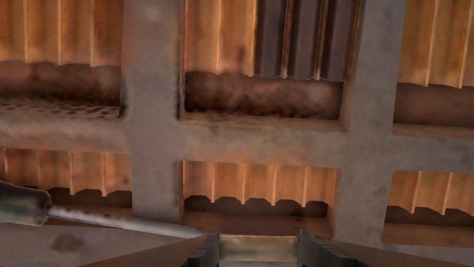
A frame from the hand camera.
* **the green-handled screwdriver lateral offset from the fingertips:** Left: 0.094 metres
* **the green-handled screwdriver offset from fingertips along pointing direction:** 0.039 metres
